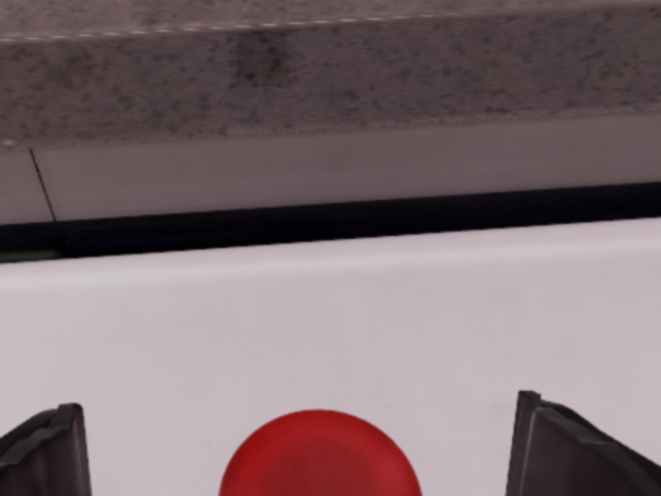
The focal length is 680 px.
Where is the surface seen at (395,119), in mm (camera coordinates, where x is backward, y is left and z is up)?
(-237, -22, 44)

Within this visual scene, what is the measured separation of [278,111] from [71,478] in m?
0.150

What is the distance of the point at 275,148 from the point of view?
0.856 ft

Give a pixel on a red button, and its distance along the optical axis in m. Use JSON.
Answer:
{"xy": [286, 486], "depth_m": 0.123}

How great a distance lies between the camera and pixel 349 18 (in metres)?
0.210

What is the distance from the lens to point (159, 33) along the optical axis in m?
0.204

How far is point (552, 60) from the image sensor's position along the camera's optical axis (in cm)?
22.9

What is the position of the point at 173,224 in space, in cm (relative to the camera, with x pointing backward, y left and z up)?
(-29.9, 7.0, 1.0)

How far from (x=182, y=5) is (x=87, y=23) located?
0.030m

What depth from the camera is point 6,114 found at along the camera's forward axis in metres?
0.216

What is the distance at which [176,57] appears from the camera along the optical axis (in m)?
0.210

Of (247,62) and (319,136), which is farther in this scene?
(319,136)

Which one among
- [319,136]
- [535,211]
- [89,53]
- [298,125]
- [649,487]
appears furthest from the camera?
[535,211]

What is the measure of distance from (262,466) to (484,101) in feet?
0.513

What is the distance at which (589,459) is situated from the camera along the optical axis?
88mm

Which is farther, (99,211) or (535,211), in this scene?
(535,211)

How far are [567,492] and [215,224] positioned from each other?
228 mm

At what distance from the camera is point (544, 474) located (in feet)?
0.335
